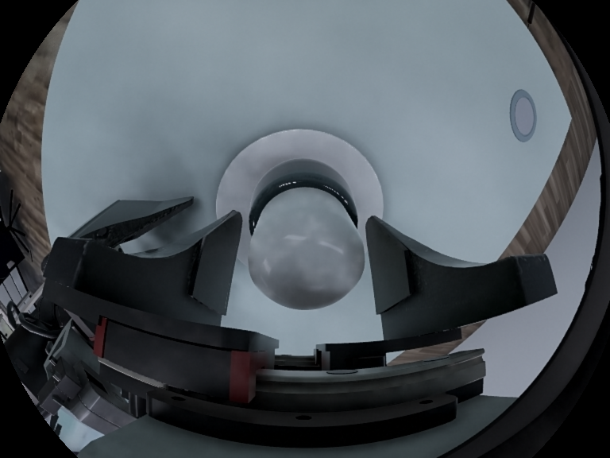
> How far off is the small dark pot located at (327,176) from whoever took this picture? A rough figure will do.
0.12 m
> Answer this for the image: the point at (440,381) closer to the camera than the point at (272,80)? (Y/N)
Y
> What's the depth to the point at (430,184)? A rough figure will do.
0.17 m
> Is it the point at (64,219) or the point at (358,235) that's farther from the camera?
the point at (64,219)
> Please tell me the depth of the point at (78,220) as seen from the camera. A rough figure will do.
0.17 m
